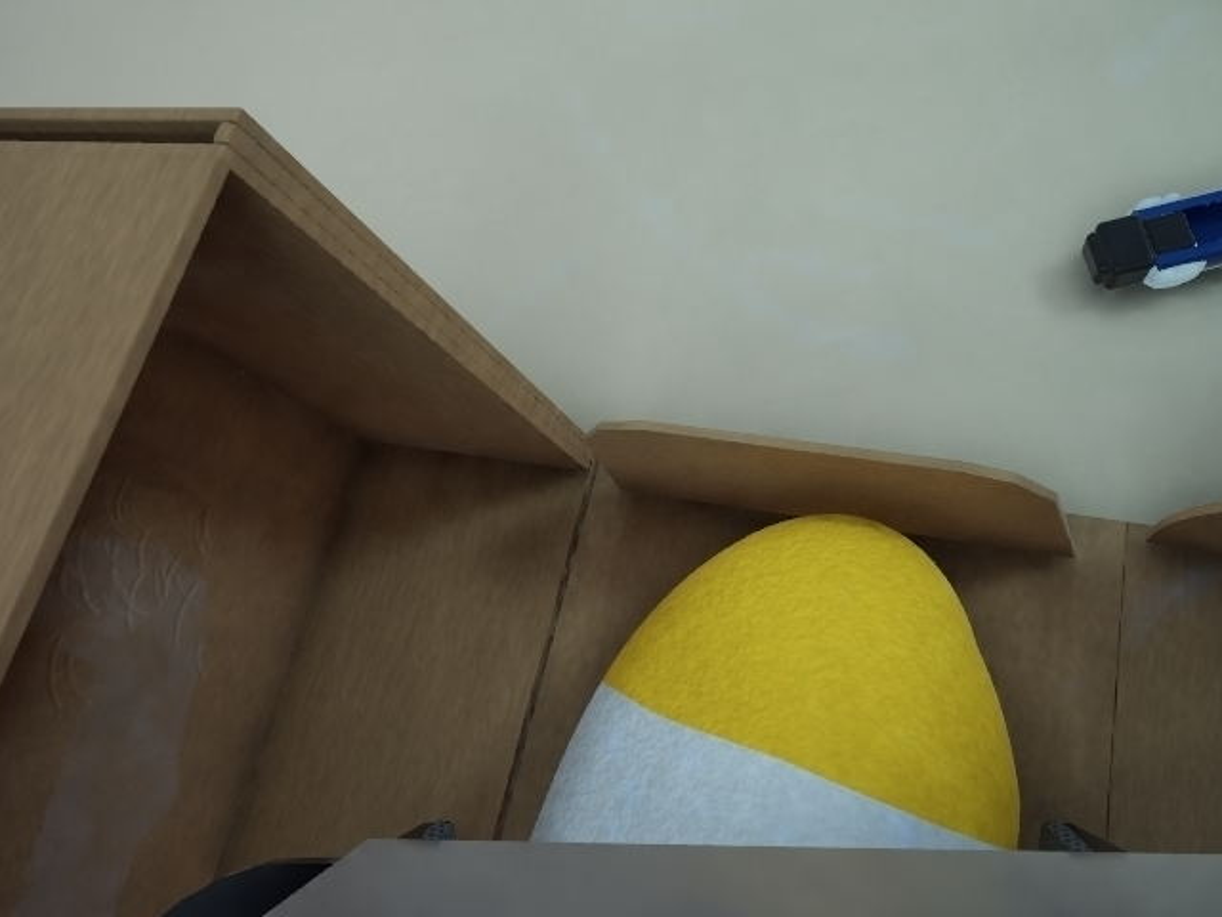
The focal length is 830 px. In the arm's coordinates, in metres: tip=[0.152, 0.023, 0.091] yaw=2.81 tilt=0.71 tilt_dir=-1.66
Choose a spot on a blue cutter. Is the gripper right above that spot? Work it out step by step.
Blue cutter: at (1219, 224)
Going straight down, the gripper lands at: (771, 820)
Offset right in the image ≈ 0.085 m
Offset up in the image ≈ 0.101 m
Image right, in the arm's axes = (cos(yaw), sin(yaw)) = (cos(2.81), sin(2.81)) = (-0.946, 0.326)
Image up, in the arm's axes = (-sin(yaw), cos(yaw)) = (-0.326, -0.946)
Move = offset right × image right + offset up × image up = 0.085 × (-0.946, 0.326) + 0.101 × (-0.326, -0.946) = (-0.113, -0.068) m
New position = tip + move = (0.152, 0.023) + (-0.113, -0.068) = (0.039, -0.045) m
Length of the move = √((-0.113)² + (-0.068)²) = 0.132 m
Lined up (within 0.02 m)? 0.132 ≥ 0.02, so no
